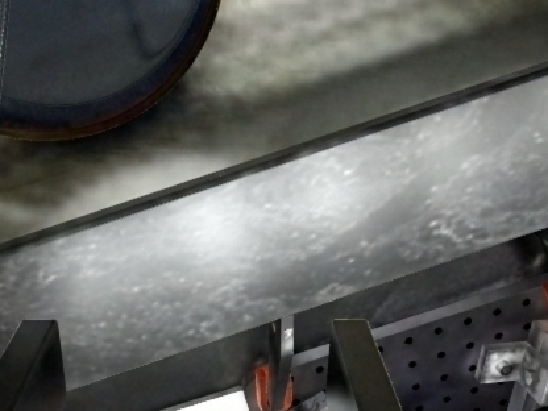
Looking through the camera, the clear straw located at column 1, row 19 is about 0.320 metres away.
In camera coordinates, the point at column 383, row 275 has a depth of 0.310 metres.
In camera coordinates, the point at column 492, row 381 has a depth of 0.505 metres.
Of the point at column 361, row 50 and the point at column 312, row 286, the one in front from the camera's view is the point at column 312, row 286.
